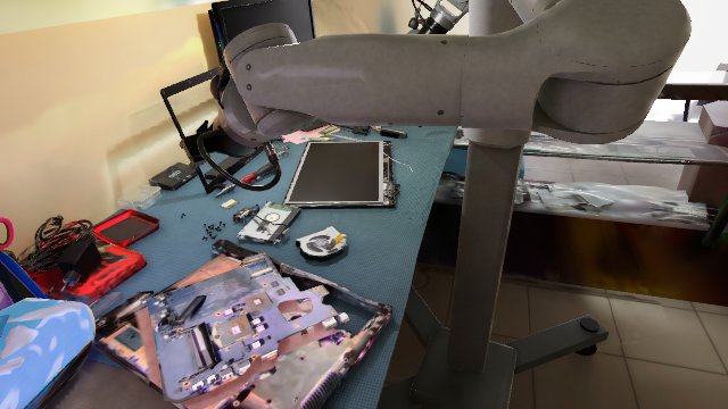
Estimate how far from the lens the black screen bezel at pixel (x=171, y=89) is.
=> 81.3 cm.
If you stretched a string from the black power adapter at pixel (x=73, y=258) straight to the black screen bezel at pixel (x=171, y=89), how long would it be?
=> 36.8 cm.
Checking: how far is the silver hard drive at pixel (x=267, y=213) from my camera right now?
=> 77.9 cm.
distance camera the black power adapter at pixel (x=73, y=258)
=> 60.7 cm.
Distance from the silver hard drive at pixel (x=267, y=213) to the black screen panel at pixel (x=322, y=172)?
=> 19.5 cm.
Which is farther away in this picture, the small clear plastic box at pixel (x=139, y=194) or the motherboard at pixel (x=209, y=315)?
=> The small clear plastic box.
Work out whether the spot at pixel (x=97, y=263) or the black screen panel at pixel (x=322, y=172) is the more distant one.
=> The black screen panel at pixel (x=322, y=172).
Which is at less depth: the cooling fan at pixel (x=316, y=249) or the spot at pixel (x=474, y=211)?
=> The cooling fan at pixel (x=316, y=249).
